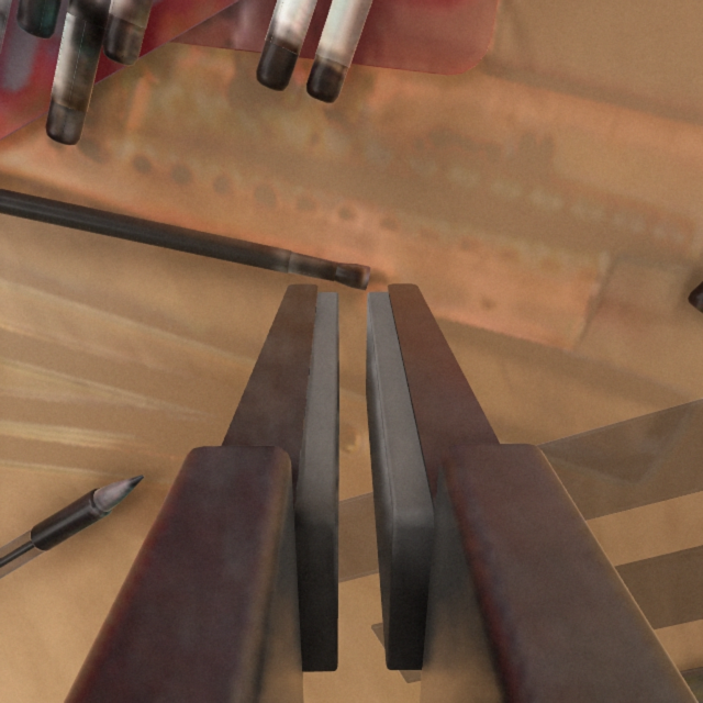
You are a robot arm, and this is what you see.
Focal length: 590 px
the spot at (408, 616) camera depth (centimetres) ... 5
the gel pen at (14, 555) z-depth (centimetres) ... 17
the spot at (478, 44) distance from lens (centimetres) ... 12
